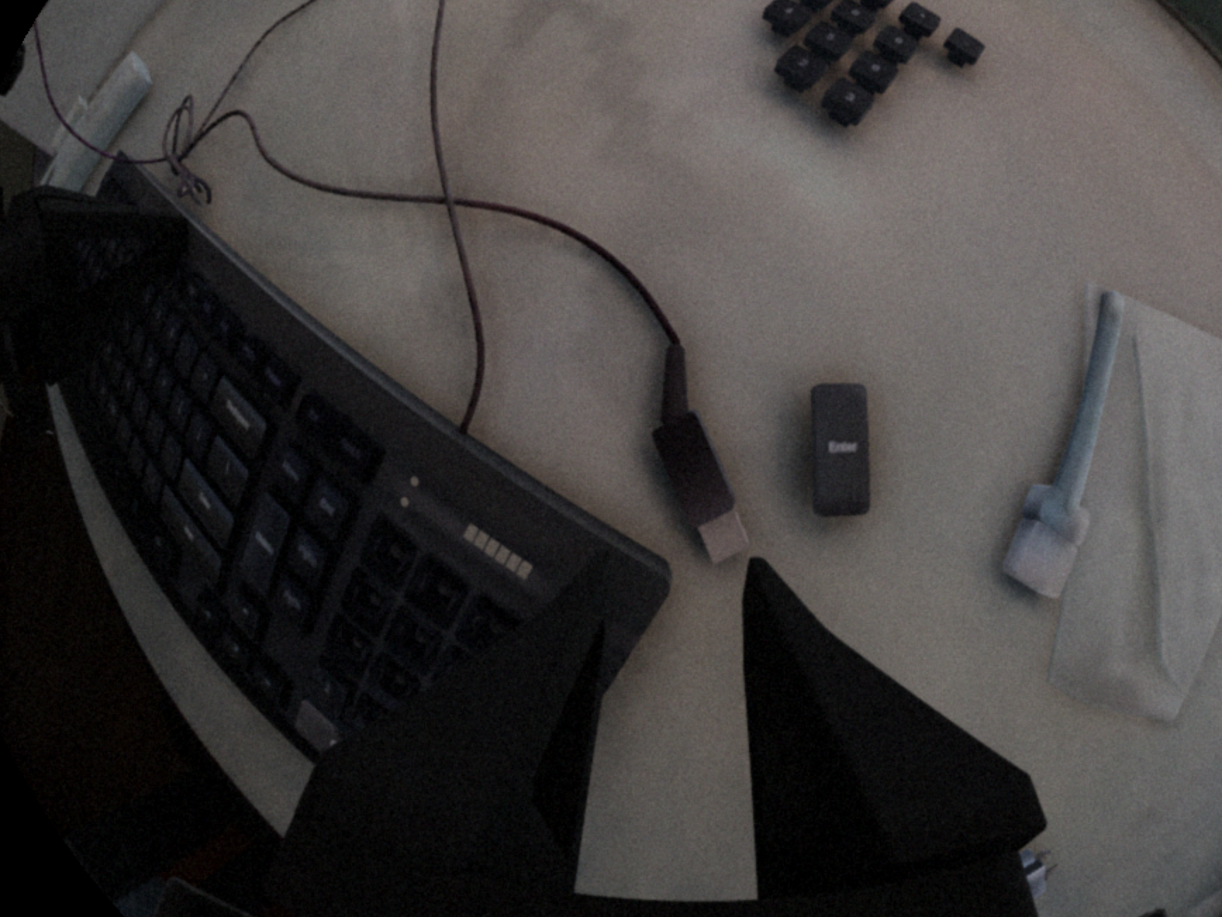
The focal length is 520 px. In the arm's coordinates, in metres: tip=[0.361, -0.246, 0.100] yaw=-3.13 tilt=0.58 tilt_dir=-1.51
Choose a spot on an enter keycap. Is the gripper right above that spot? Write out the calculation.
Enter keycap: at (843, 427)
Going straight down, the gripper lands at: (682, 550)
Gap right in the image ~ 0.043 m
Gap up in the image ~ 0.037 m
Image right, in the arm's axes = (cos(yaw), sin(yaw)) = (cos(-3.13), sin(-3.13)) = (-1.000, -0.012)
Image up, in the arm's axes = (-sin(yaw), cos(yaw)) = (0.012, -1.000)
Move = gap right * image right + gap up * image up = 0.043 * (-1.000, -0.012) + 0.037 * (0.012, -1.000) = (-0.043, -0.038) m
Goal = tip + move = (0.361, -0.246) + (-0.043, -0.038) = (0.318, -0.284) m
Length of the move = sqrt((-0.043)**2 + (-0.038)**2) = 0.057 m
Lined up (within 0.02 m)? 0.057 >= 0.02, so no
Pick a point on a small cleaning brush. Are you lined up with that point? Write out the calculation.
Small cleaning brush: at (1027, 559)
Going straight down, the gripper lands at: (682, 550)
Gap right in the image ~ 0.111 m
Gap up in the image ~ -0.002 m
Image right, in the arm's axes = (cos(yaw), sin(yaw)) = (cos(-3.13), sin(-3.13)) = (-1.000, -0.012)
Image up, in the arm's axes = (-sin(yaw), cos(yaw)) = (0.012, -1.000)
Move = gap right * image right + gap up * image up = 0.111 * (-1.000, -0.012) + (-0.002) * (0.012, -1.000) = (-0.111, 0.001) m
Goal = tip + move = (0.361, -0.246) + (-0.111, 0.001) = (0.250, -0.245) m
Length of the move = sqrt((-0.111)**2 + 0.001**2) = 0.111 m
Lined up (within 0.02 m)? 0.111 >= 0.02, so no
